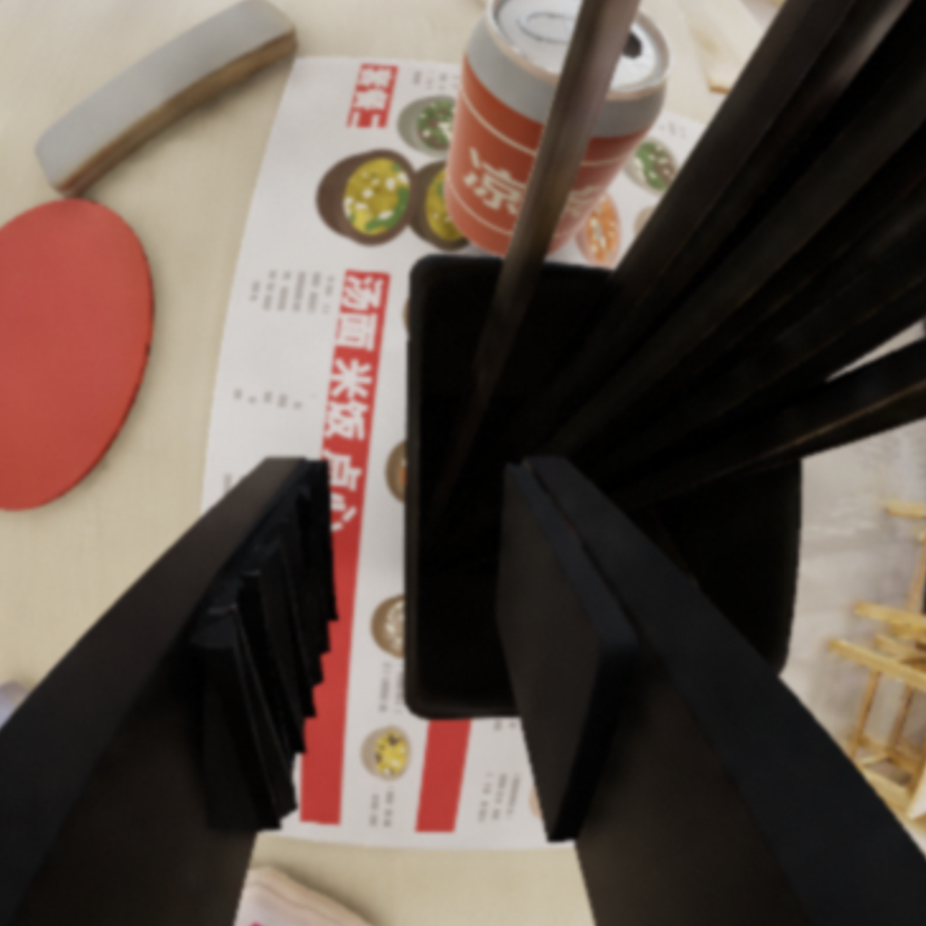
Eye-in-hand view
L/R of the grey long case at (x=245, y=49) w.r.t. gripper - Left.
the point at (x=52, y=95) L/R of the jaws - Left.
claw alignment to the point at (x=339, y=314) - Left 35 mm / up 37 mm.
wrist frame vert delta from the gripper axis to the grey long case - Up 195 mm.
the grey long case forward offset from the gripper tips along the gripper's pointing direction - 189 mm.
